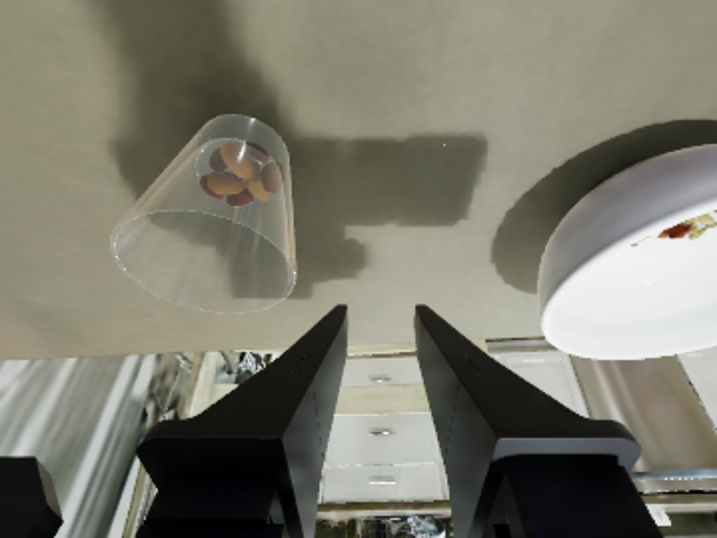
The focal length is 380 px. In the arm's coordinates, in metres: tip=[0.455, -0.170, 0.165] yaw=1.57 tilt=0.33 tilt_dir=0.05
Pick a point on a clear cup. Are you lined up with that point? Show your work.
Clear cup: pixel (200, 201)
Where the gripper would land: (375, 139)
Error right in the picture ≈ -0.066 m
Error up in the picture ≈ 0.029 m, ignoring height (the point only appears below the landing spot because of the viewpoint)
Picture right, in the arm's axes = (cos(yaw), sin(yaw)) = (cos(1.57), sin(1.57)) = (0.001, 1.000)
Picture up, in the arm's axes = (-sin(yaw), cos(yaw)) = (-1.000, 0.001)
Move = error right × picture right + error up × picture up = -0.066 × (0.001, 1.000) + 0.029 × (-1.000, 0.001) = (-0.029, -0.066) m
New position = tip + move = (0.455, -0.170) + (-0.029, -0.066) = (0.426, -0.236) m
Distance to move = √((-0.029)² + (-0.066)²) = 0.072 m
Lined up (within 0.02 m)? 0.072 ≥ 0.02, so no
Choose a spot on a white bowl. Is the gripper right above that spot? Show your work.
White bowl: pixel (650, 301)
Where the gripper would land: (375, 139)
Error right in the picture ≈ 0.203 m
Error up in the picture ≈ -0.112 m
Picture right, in the arm's axes = (cos(yaw), sin(yaw)) = (cos(1.57), sin(1.57)) = (0.001, 1.000)
Picture up, in the arm's axes = (-sin(yaw), cos(yaw)) = (-1.000, 0.001)
Move = error right × picture right + error up × picture up = 0.203 × (0.001, 1.000) + (-0.112) × (-1.000, 0.001) = (0.112, 0.203) m
New position = tip + move = (0.455, -0.170) + (0.112, 0.203) = (0.567, 0.033) m
Distance to move = √(0.112² + 0.203²) = 0.232 m
Lined up (within 0.02 m)? 0.232 ≥ 0.02, so no
